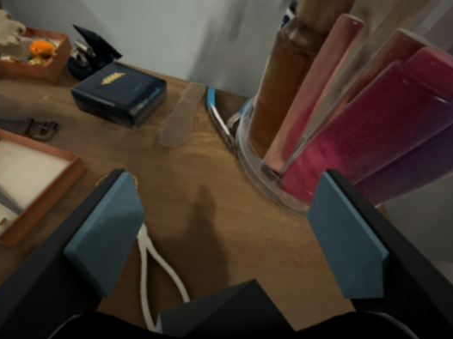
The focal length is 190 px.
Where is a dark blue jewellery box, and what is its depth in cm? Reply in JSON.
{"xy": [131, 105], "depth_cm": 22.9}
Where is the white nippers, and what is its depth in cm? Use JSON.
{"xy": [143, 233], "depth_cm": 17.5}
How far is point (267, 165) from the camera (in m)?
0.21
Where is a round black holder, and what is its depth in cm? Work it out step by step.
Position in the image: (89, 67)
Edges: (68, 72), (100, 36)
Size in the image = √((100 - 68)² + (72 - 36)²) = 48 px
Real size ≈ 6.6 cm
Depth = focal length × real size / size in the image = 190 × 6.6 / 48 = 26.1 cm
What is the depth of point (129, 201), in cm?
8.1
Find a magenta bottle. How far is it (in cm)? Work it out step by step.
Position in the image: (354, 136)
Edges: (358, 95), (397, 157)
Size in the image = √((397 - 358)² + (157 - 95)²) = 73 px
Real size ≈ 5.2 cm
Depth = focal length × real size / size in the image = 190 × 5.2 / 73 = 13.5 cm
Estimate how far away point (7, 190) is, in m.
0.17
